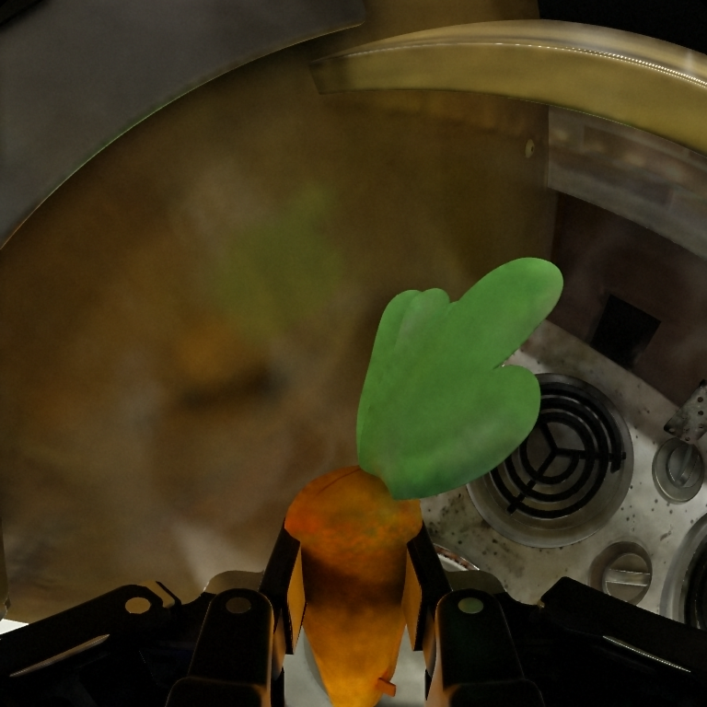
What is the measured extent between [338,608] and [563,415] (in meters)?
0.21

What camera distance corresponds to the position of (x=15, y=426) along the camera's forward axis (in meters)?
0.05

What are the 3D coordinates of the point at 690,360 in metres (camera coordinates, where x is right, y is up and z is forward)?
(0.244, -0.005, 0.161)

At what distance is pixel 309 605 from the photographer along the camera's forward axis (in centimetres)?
7.3

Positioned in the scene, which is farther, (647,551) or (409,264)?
(647,551)

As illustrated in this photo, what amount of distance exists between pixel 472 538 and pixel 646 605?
14.9cm

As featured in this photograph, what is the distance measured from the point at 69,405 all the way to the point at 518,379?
4.03 inches

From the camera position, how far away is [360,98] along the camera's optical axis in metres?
0.07

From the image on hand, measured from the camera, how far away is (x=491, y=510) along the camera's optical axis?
7.77 inches

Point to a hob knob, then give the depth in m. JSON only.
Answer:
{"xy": [631, 578], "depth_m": 0.129}

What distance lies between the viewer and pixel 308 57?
0.185ft

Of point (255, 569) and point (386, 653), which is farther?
point (255, 569)

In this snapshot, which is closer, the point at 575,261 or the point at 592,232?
the point at 592,232

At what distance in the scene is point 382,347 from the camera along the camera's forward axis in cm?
10.0

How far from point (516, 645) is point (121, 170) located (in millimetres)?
112

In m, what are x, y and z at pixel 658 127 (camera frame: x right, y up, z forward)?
(0.036, 0.026, 0.022)

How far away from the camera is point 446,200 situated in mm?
113

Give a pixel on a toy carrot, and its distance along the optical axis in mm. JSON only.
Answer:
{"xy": [436, 385], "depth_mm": 77}

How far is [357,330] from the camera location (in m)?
0.12
